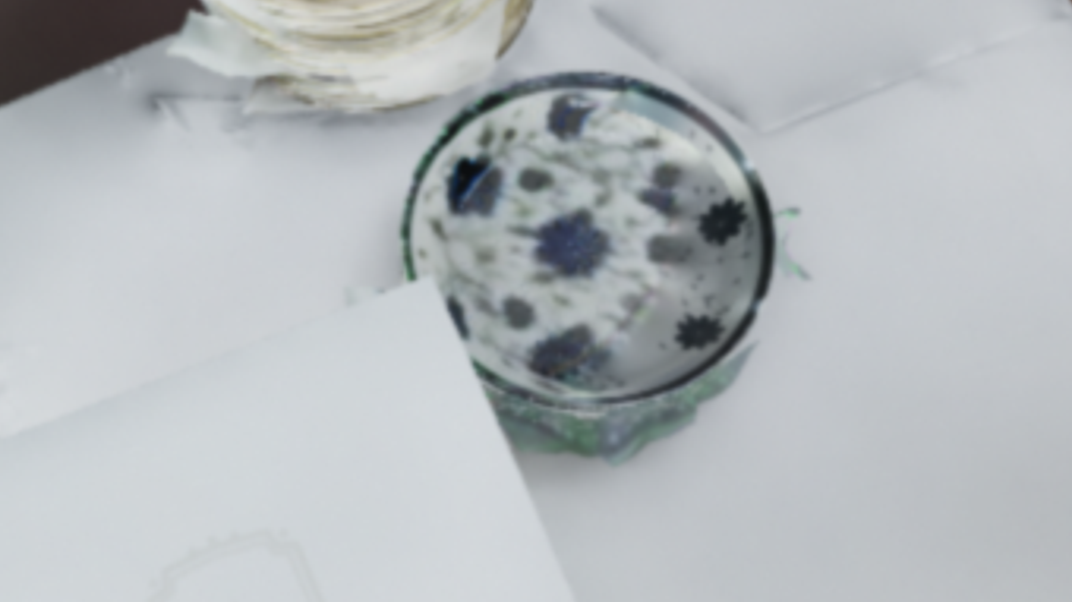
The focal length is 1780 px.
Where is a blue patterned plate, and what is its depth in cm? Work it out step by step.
Position in the image: (600, 203)
Opposite edges: (485, 94), (698, 377)
Span in the image = √((698 - 485)² + (377 - 94)²) = 354 px
Real span ≈ 18.4 cm
Depth = focal length · real span / span in the image = 1780 · 18.4 / 354 = 92.5 cm
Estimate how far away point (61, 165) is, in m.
1.03
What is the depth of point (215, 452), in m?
0.57
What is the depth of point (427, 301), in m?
0.58
